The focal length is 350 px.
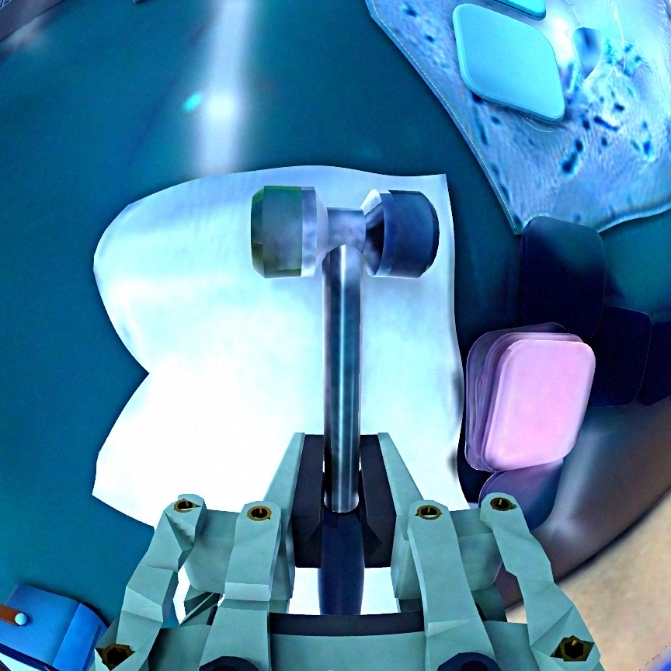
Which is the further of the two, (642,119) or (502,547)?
(642,119)

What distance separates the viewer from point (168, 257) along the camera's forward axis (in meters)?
0.13

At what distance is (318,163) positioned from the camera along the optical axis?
0.439ft

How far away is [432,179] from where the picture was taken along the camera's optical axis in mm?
137

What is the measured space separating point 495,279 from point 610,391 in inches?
4.73

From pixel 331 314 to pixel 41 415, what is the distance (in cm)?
15.9

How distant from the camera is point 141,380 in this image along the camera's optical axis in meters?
0.14

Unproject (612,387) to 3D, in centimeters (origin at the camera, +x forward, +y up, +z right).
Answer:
(17.5, -3.2, 17.8)

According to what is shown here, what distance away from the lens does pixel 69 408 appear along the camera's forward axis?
0.14 m

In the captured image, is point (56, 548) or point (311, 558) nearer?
point (311, 558)

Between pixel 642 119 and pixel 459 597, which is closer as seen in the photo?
pixel 459 597

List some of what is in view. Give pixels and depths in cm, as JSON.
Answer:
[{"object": "light blue rounded square", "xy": [491, 64], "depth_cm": 12.5}, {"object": "bright cyan square cap", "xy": [527, 0], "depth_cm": 11.8}, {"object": "hammer", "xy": [373, 237], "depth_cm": 10.1}, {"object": "blue box", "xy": [60, 620], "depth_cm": 12.8}]

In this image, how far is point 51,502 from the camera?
0.14 meters

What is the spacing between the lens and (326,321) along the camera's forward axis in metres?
0.11

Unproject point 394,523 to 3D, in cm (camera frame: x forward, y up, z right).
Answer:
(8.4, -5.0, 1.6)

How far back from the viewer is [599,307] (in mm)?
162

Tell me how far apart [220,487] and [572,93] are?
29.0 cm

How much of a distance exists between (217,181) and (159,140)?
0.118 ft
